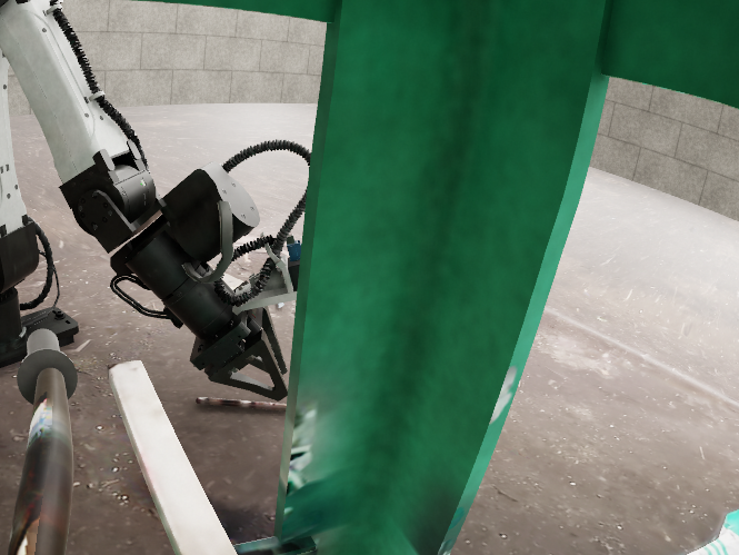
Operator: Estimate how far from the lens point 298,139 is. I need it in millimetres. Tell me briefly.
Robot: Somewhere near 2247mm.
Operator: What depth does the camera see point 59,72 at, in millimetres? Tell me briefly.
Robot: 430mm or so.
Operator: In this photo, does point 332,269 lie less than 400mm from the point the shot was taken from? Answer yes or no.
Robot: Yes
